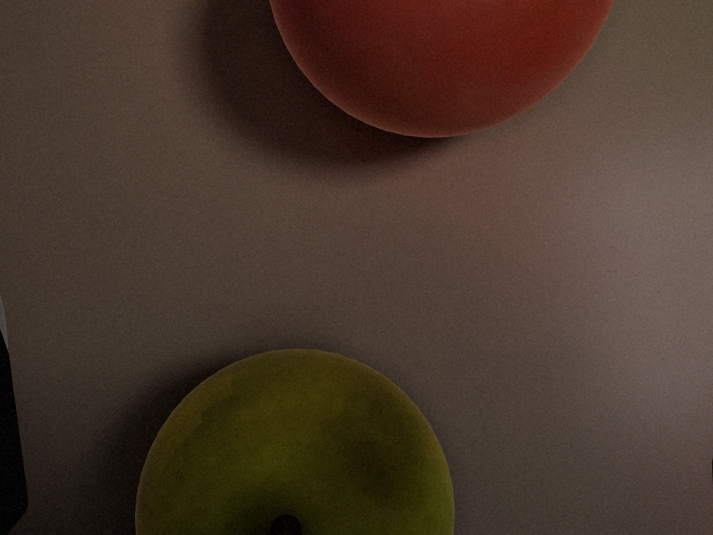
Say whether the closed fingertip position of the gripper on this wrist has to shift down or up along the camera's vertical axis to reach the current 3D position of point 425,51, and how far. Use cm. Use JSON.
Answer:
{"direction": "up", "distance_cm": 5.6}

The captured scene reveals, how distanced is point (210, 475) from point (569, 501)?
0.099m

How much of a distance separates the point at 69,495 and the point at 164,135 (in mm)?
100

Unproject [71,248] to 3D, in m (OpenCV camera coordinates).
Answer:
(-0.078, -0.005, 0.181)

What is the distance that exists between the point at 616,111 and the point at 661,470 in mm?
93

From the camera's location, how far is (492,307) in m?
0.179

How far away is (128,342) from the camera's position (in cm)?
17.9

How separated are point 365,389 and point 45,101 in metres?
0.124

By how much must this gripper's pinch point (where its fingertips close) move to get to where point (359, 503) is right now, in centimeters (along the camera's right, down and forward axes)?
(0.0, 2.5, 4.3)

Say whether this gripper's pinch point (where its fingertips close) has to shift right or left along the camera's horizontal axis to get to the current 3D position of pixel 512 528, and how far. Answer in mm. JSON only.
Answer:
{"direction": "right", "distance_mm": 39}

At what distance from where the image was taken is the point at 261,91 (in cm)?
18.4

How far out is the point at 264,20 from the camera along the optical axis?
186mm

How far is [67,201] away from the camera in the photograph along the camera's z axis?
0.182 meters

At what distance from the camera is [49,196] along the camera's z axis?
183 millimetres

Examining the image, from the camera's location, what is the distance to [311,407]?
0.125m

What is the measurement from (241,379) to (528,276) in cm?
8.5

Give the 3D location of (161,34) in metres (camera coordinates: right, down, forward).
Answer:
(-0.054, -0.065, 0.186)

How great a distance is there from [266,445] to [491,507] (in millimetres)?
79

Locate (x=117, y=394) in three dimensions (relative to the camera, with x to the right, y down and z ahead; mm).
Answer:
(-64, 34, 178)

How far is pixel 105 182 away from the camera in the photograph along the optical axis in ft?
0.599

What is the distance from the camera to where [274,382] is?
0.425ft

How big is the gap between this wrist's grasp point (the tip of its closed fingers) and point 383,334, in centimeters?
10.1
